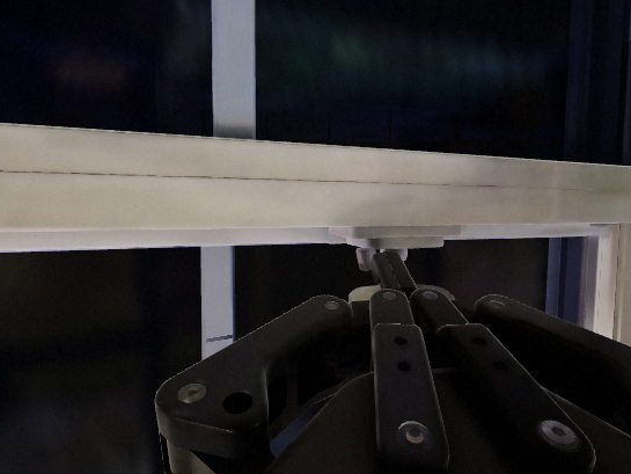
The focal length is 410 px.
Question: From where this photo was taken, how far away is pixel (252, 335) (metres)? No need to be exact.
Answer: Somewhere near 0.10 m.

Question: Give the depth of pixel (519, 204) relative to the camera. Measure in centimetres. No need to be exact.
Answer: 20 cm from the camera.

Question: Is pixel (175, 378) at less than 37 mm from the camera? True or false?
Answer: false

